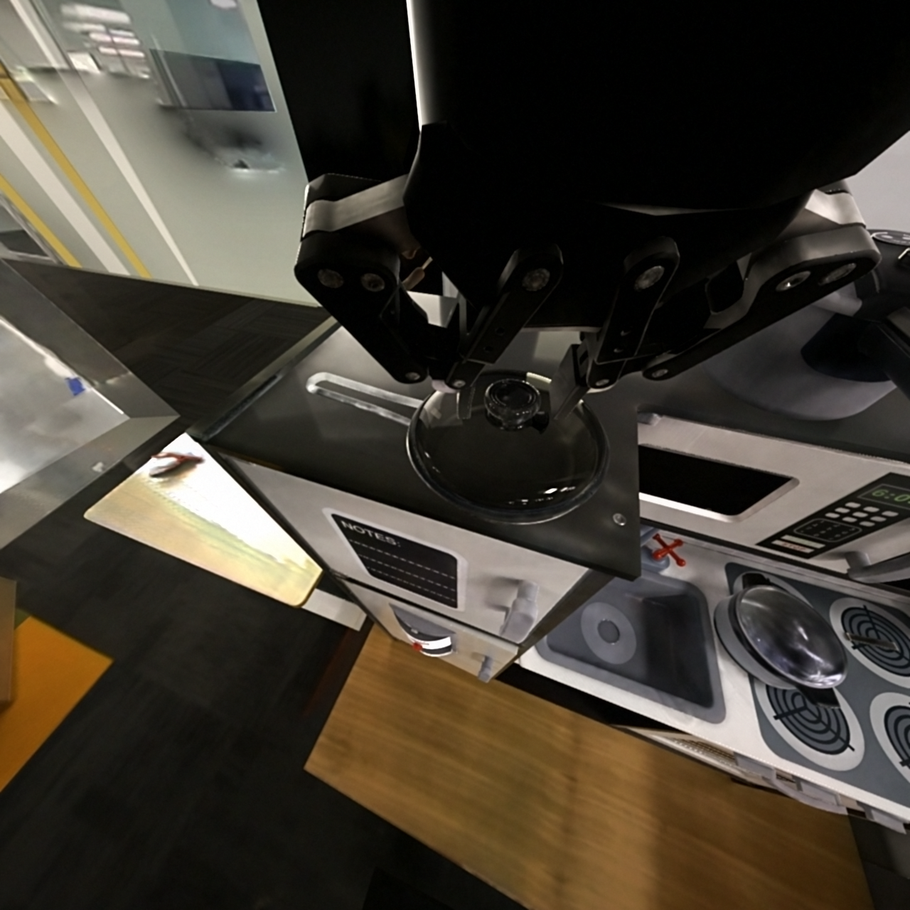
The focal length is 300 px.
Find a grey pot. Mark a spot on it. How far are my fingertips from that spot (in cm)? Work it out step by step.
Where the fingertips would meet: pixel (510, 401), depth ≈ 17.1 cm
Grey pot: pixel (807, 655), depth ≈ 43.7 cm
Forward = object depth − fingertip depth = 43.7 − 17.1 = 26.6 cm
Right of the fingertips ≈ 47.5 cm
Down from the fingertips ≈ 31.7 cm
Distance = √(forward² + right² + down²) = √(26.6² + 47.5² + 31.7²) = 63.0 cm
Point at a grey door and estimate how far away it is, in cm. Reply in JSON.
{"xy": [428, 635], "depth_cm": 45.1}
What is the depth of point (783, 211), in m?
0.061
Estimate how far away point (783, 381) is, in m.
0.216
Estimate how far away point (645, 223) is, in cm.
6.2
